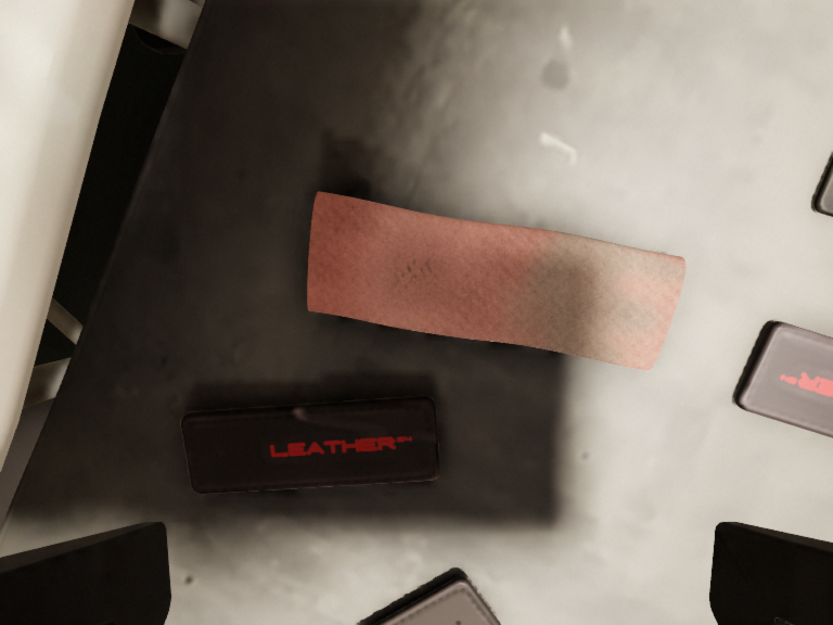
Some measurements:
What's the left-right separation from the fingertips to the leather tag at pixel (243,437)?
Left by 0.048 meters

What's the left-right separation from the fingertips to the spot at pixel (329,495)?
Left by 0.027 meters

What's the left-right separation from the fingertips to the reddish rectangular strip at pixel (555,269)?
Right by 0.029 meters

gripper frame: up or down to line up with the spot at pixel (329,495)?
Down

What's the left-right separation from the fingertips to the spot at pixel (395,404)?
Left by 0.009 meters

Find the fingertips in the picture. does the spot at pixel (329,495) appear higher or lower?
Higher

